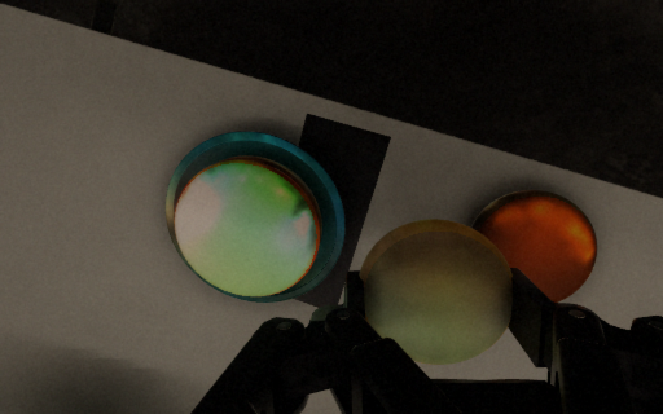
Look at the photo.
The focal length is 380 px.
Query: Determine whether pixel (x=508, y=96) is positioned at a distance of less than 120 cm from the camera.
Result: yes
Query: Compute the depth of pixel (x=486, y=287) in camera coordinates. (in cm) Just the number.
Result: 14.7
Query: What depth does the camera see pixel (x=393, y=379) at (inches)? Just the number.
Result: 3.4
